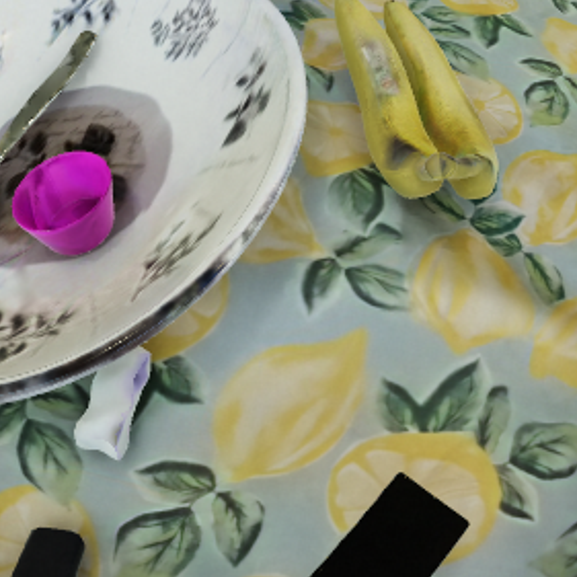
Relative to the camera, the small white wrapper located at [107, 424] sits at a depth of 23.6 cm.
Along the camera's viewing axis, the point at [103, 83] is 35.5 cm out.
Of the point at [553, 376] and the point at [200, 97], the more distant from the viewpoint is the point at [200, 97].
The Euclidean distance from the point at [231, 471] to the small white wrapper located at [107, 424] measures 6.2 cm.
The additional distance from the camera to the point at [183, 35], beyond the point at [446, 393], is 8.4 cm.
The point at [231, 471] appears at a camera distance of 24.7 cm.
